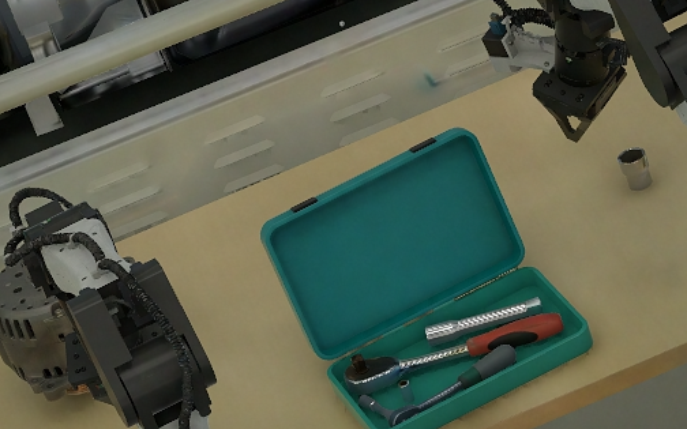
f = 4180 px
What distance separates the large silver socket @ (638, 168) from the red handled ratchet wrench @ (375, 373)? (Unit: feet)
approximately 1.3 feet
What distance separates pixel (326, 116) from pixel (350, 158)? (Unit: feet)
approximately 0.3 feet
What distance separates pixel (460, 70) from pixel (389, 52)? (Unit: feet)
approximately 0.3 feet
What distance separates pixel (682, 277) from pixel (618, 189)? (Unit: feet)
approximately 0.7 feet
